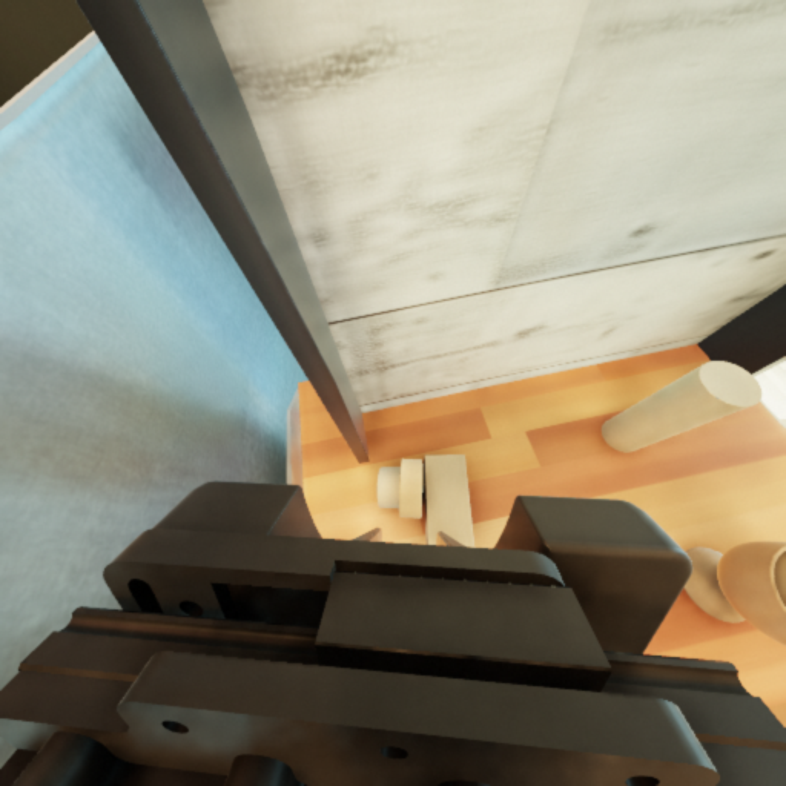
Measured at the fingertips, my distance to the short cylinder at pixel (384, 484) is forty-nine millimetres.
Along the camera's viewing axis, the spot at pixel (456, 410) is two hundred forty-eight millimetres out.
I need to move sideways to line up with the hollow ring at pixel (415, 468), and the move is three millimetres right.
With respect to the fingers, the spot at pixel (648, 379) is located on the right.
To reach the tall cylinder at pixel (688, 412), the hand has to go right.
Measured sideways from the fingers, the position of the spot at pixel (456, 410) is forty millimetres right.
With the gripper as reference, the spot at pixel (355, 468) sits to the left.
